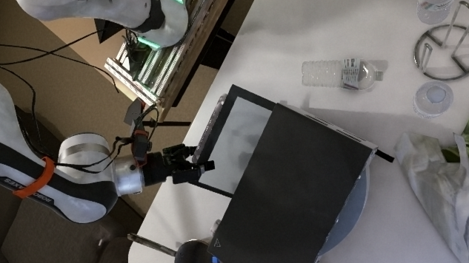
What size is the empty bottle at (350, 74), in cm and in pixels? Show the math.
True size ≈ 18.4 cm
Edges: (302, 74), (383, 74)
Size in the image = 383 - 302 = 81 px
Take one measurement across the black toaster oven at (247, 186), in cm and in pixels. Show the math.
True size ≈ 41.3 cm
Edges: (192, 157), (345, 237)
Size in the image = sqrt((345 - 192)^2 + (237 - 157)^2) = 173 px
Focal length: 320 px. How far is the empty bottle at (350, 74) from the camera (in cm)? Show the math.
Depth = focal length * true size / size in the image = 320 * 18.4 / 81 = 72.7 cm
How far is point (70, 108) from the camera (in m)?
2.374
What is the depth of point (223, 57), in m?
1.172
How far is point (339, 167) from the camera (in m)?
0.593
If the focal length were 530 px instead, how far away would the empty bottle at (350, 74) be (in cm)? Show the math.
Depth = focal length * true size / size in the image = 530 * 18.4 / 81 = 120.4 cm
